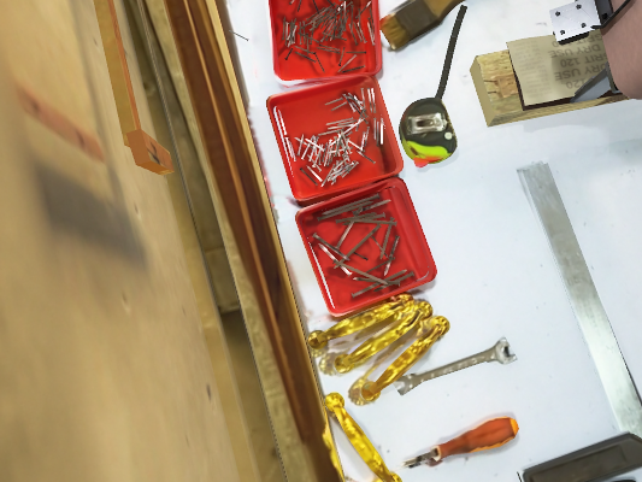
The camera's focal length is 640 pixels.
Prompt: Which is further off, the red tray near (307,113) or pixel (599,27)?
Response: the red tray near (307,113)

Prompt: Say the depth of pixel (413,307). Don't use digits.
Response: six hundred forty-eight millimetres

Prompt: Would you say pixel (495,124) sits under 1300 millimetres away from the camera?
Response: yes

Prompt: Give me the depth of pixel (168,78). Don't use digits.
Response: six hundred fifty millimetres

